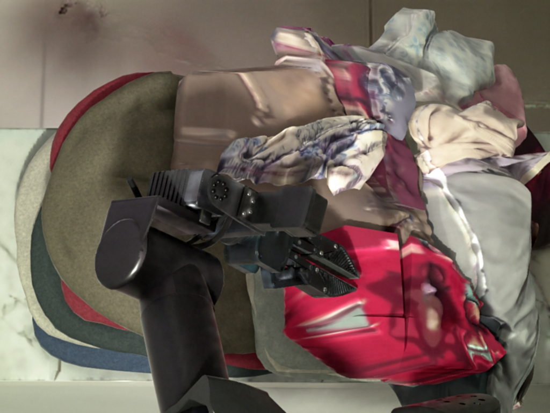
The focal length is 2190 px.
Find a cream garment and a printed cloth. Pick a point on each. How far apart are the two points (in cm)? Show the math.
Cream garment: pixel (439, 126), depth ≈ 260.6 cm
Printed cloth: pixel (277, 161), depth ≈ 254.1 cm
Offset in the image plane ≈ 19.6 cm
Depth offset = 260.6 - 254.1 = 6.5 cm
Total distance = √(offset in the image plane² + depth offset²) = √(19.6² + 6.5²) = 20.6 cm
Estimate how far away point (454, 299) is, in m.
2.540
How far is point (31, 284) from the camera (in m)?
2.716
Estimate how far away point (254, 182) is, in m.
2.543
